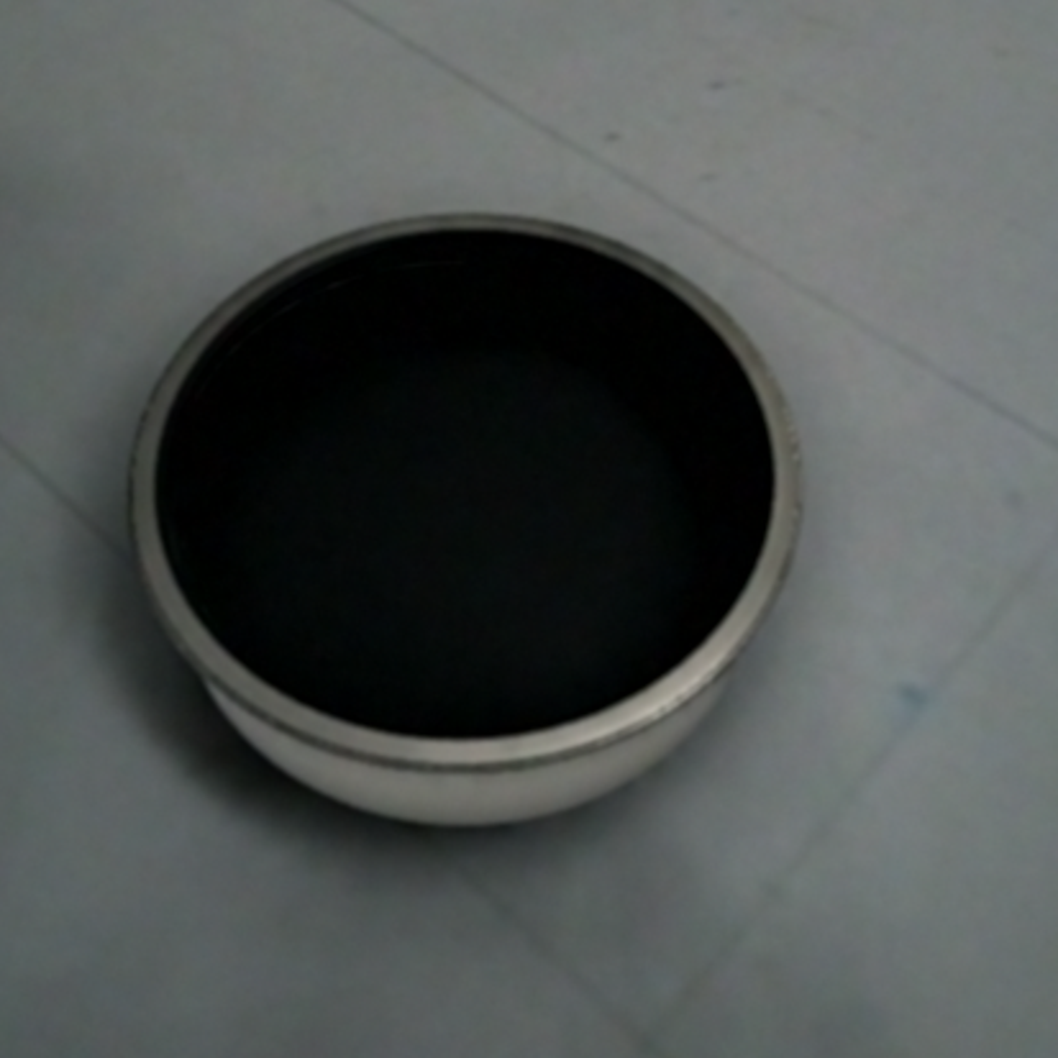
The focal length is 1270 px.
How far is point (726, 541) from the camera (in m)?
0.150
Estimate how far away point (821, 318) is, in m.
0.176
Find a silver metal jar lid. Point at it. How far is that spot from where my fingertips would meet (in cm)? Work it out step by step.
Where the fingertips would meet: pixel (470, 447), depth ≈ 7.8 cm
Silver metal jar lid: pixel (447, 421), depth ≈ 16.1 cm
Forward = object depth - fingertip depth = 16.1 - 7.8 = 8.3 cm
Right of the fingertips ≈ -0.4 cm
Down from the fingertips ≈ -0.6 cm
Straight-line distance = √(forward² + right² + down²) = √(8.3² + (-0.4)² + (-0.6)²) = 8.3 cm
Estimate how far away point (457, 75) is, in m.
0.206
